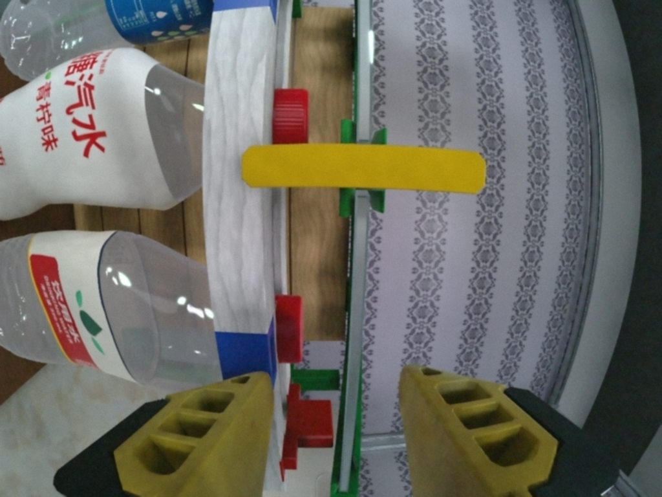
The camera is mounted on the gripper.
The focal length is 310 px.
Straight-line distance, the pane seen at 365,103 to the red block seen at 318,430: 14 centimetres.
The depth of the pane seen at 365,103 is 7 centimetres.
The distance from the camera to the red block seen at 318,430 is 13 centimetres.
